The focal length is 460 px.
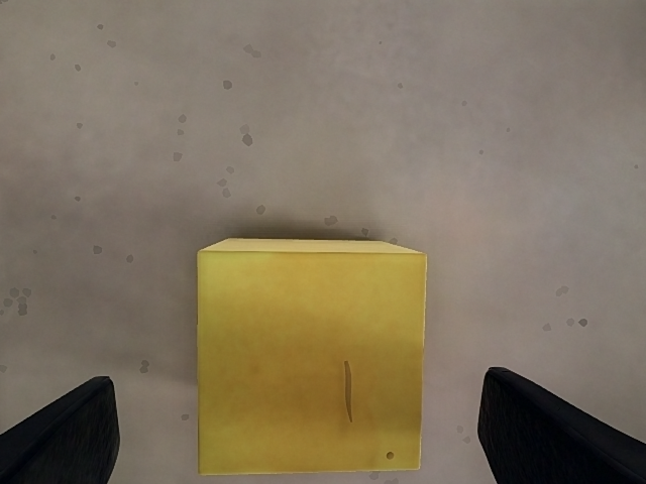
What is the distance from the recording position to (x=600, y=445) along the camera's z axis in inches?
3.22

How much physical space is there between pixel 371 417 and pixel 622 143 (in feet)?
0.503

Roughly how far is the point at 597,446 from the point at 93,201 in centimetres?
17.0

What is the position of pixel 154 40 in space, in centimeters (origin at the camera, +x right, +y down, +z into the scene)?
(-6.2, -7.5, 17.0)

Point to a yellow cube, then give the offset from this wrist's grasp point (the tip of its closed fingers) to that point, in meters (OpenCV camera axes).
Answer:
(277,352), offset (-0.007, -0.013, 0.000)

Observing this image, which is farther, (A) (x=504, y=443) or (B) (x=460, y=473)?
(B) (x=460, y=473)

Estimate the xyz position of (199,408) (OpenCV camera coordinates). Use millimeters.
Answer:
(-32, 44, 120)

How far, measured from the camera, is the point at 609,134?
186 millimetres

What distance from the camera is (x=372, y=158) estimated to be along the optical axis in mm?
179

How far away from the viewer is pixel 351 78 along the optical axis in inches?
6.95

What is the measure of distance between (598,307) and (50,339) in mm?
218

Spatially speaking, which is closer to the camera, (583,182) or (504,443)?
(504,443)

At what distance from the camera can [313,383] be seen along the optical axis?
0.122 meters

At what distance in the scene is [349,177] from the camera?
0.179 meters

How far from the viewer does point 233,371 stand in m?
0.120

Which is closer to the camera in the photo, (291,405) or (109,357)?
(291,405)

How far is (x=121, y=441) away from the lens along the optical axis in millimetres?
178

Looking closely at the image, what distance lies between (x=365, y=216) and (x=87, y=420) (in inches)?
4.58
